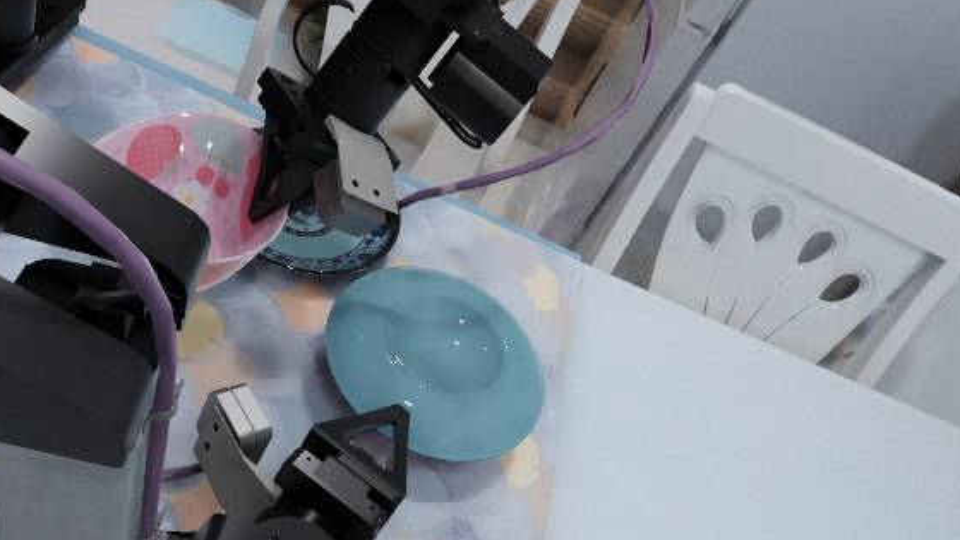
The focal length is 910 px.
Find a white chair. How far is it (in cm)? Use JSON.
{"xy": [746, 288], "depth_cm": 106.5}
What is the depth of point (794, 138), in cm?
97.5
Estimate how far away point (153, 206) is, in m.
0.31
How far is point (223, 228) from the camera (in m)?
0.68
